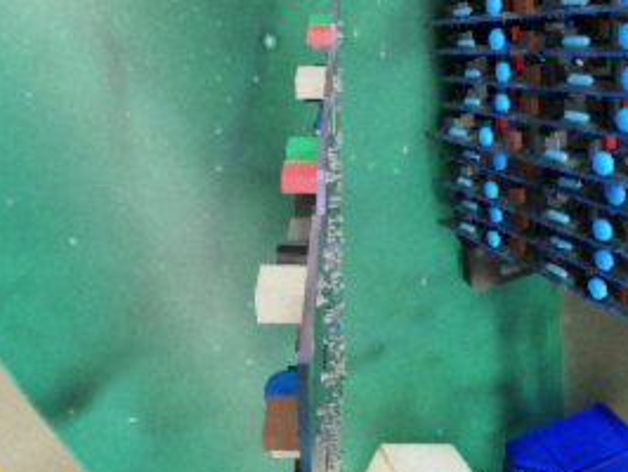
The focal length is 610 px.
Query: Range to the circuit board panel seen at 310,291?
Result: 3.7 inches
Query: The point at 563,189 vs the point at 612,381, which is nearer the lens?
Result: The point at 563,189
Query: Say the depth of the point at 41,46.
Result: 11.4 inches
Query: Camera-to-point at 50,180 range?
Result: 12.6 inches
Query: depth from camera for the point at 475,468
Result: 22.7 inches
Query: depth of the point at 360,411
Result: 19.0 inches
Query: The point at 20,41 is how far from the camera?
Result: 11.2 inches
